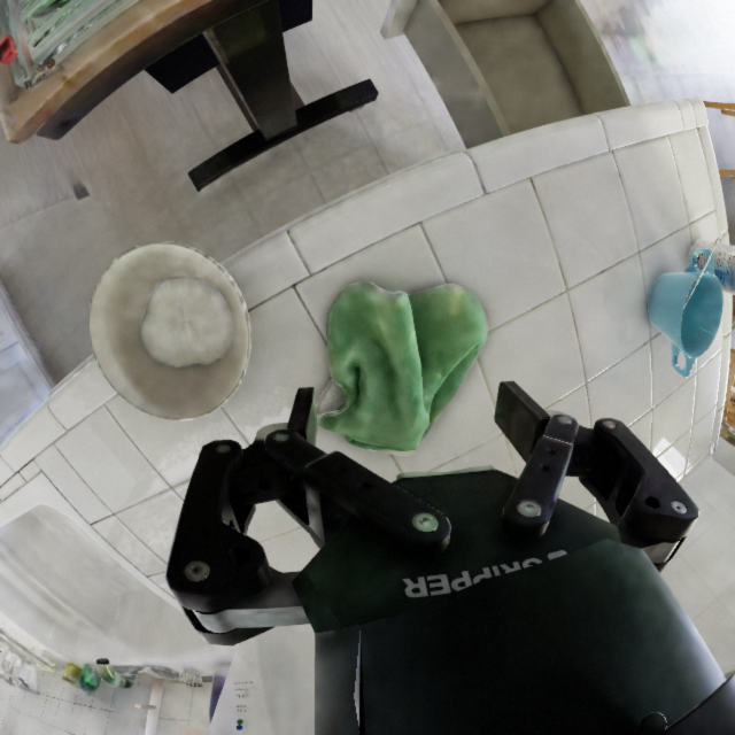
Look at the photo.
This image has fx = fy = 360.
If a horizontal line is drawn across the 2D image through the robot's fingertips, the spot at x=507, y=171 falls above it.
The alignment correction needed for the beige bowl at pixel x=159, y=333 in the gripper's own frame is 0.178 meters left and 0.005 meters up.
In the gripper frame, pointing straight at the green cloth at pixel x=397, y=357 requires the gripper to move down.
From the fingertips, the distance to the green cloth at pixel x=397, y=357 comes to 0.096 meters.
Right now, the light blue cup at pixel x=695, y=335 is 0.391 meters from the gripper tips.
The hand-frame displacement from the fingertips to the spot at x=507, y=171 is 0.107 meters right, 0.131 meters up and 0.135 meters forward.
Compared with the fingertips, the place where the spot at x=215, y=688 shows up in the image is lower.
